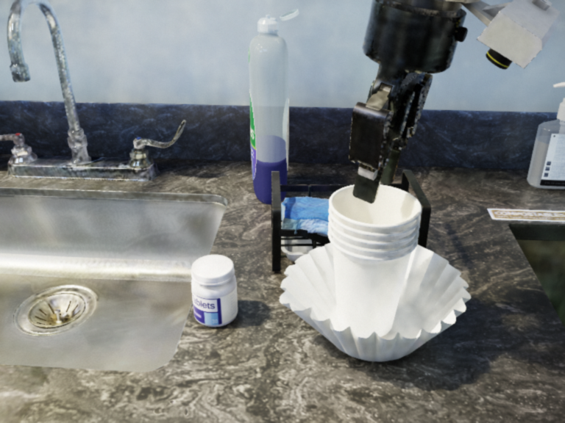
Guess how far the white jar at (x=215, y=301) is from the lens. Answer in millimetres.
Answer: 595
Guess how far the dish soap bottle at (x=269, y=92) is from the lens. Answer in millimetres.
Answer: 788
Guess how far the spot at pixel (x=348, y=9) is from the lens. Answer in millimetres.
Answer: 897
Guess how far the black wire sponge rack at (x=288, y=236) is from the lens. Answer in millimetres.
Answer: 675
Guess how far the spot at pixel (x=76, y=203) is from the lens. Answer in millimetres.
Answer: 927
